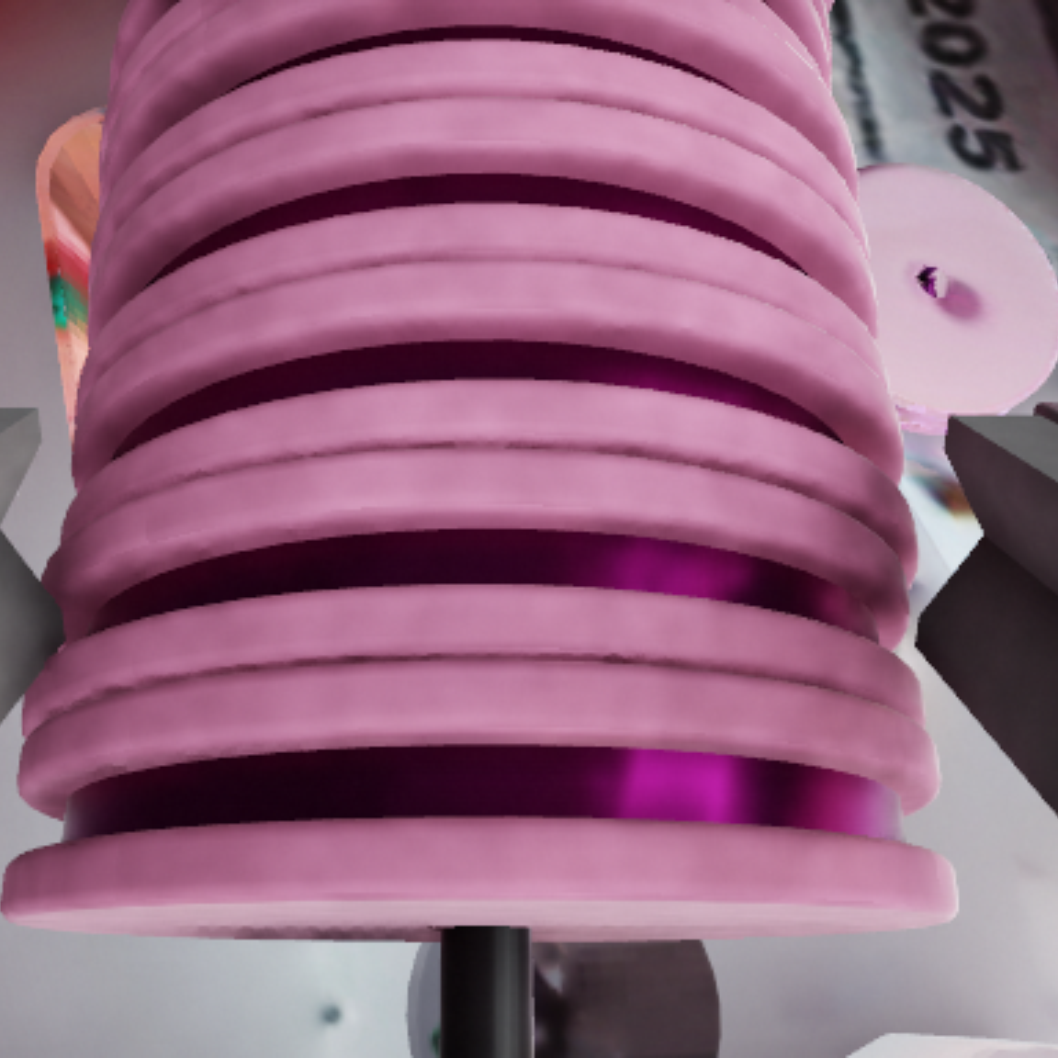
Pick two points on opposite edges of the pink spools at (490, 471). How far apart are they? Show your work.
True size ≈ 7.8 cm
Endpoints: (71, 471), (903, 471)
Size in the image = 903 - 71 = 832 px
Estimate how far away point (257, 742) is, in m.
0.081
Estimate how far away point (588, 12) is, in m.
0.103
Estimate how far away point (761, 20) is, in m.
0.113
